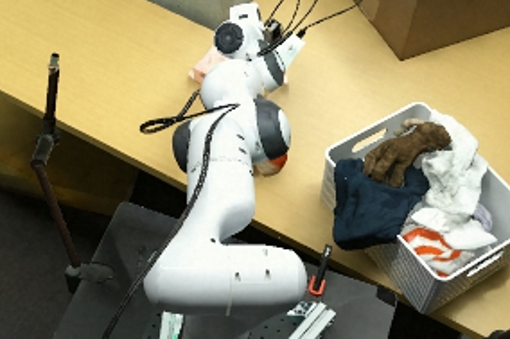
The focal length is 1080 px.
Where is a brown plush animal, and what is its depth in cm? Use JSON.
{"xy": [388, 151], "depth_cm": 232.3}
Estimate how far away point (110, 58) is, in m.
2.652
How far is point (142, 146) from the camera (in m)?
2.481
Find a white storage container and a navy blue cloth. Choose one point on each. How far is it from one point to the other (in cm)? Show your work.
White storage container: pixel (437, 293), depth: about 216.8 cm
Navy blue cloth: pixel (365, 223), depth: about 219.0 cm
Gap in the image plane: about 19.7 cm
Depth gap = 219.0 - 216.8 = 2.2 cm
Distance = sqrt(gap in the image plane^2 + depth gap^2) = sqrt(19.7^2 + 2.2^2) = 19.8 cm
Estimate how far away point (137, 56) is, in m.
2.663
